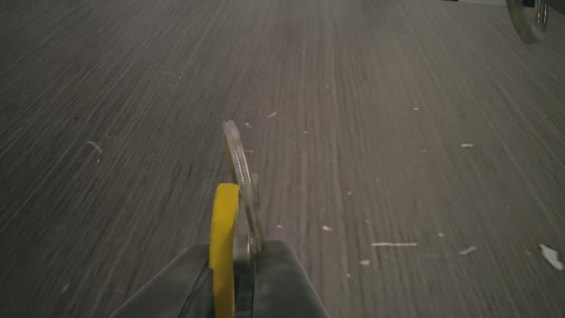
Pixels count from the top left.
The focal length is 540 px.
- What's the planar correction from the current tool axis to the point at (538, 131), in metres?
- Right by 0.142 metres, then down by 0.065 metres
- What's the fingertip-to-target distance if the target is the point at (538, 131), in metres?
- 0.251 metres
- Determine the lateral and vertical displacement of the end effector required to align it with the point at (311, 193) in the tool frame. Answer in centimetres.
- Right by 1.8 centimetres, then down by 6.1 centimetres
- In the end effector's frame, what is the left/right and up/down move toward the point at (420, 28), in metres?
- Right by 0.118 metres, then down by 0.055 metres
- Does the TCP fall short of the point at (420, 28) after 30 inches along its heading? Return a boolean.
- False
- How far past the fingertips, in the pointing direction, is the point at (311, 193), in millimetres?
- 126 millimetres
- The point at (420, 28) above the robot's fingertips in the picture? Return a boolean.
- True
